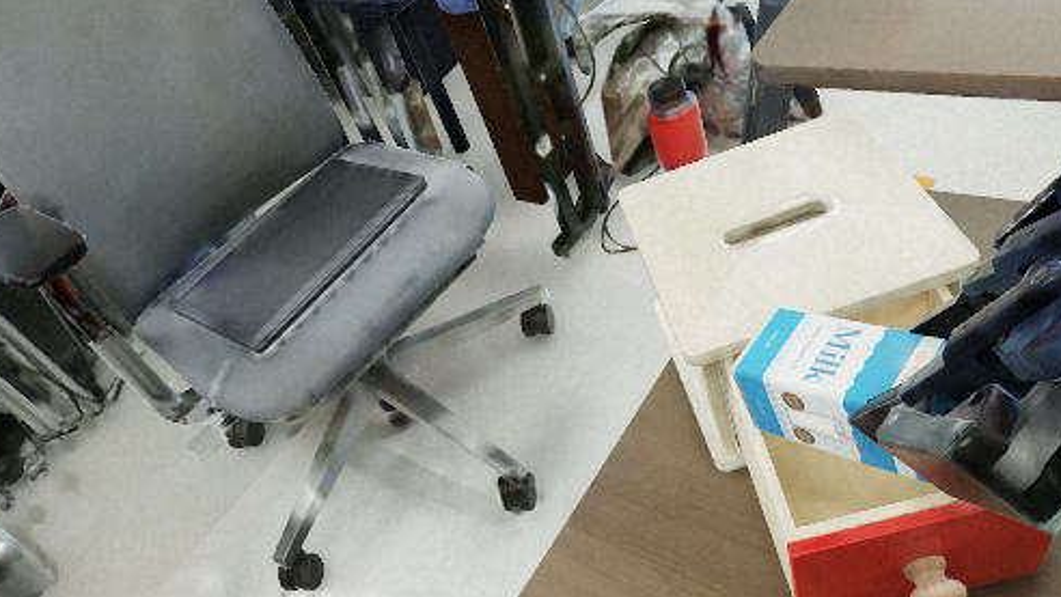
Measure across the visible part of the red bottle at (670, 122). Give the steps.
Real span ≈ 9.9 cm
Endpoints: (649, 129), (700, 114)
Apparent span = √((700 − 649)² + (129 − 114)²) = 53 px
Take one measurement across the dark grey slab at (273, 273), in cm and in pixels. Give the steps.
Real span ≈ 35.6 cm
Endpoints: (213, 333), (379, 168)
Apparent span = √((379 − 213)² + (333 − 168)²) = 234 px
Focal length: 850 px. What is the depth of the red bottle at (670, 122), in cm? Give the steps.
Distance = focal length × real span / apparent span = 850 × 9.9 / 53 = 158.8 cm
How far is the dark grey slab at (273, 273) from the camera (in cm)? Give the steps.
Distance = focal length × real span / apparent span = 850 × 35.6 / 234 = 129.3 cm
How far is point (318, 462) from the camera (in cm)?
143.4
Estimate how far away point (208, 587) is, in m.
1.491
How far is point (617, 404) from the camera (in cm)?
147.3
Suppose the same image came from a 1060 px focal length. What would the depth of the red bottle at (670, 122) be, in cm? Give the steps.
Distance = focal length × real span / apparent span = 1060 × 9.9 / 53 = 198.0 cm
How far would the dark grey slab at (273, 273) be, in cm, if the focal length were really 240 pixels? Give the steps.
Distance = focal length × real span / apparent span = 240 × 35.6 / 234 = 36.5 cm
